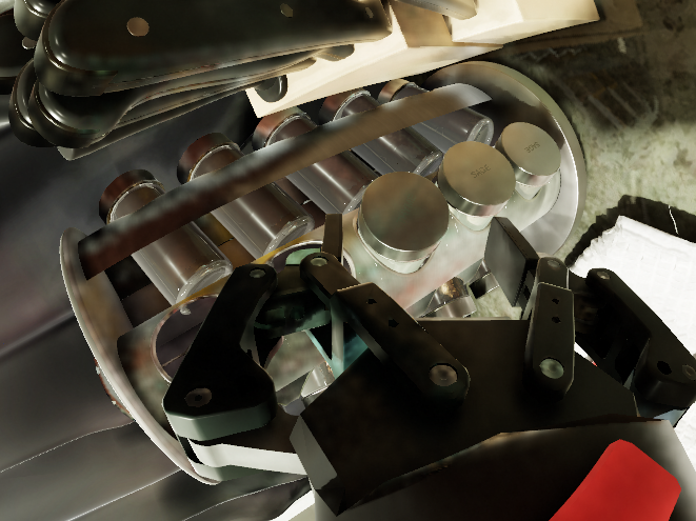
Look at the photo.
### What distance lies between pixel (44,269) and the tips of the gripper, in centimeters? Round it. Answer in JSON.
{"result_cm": 41}

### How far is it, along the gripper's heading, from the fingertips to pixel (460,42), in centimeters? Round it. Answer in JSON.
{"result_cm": 6}

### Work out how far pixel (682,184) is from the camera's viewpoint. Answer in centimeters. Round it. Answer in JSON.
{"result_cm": 19}

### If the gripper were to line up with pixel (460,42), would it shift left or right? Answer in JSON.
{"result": "right"}

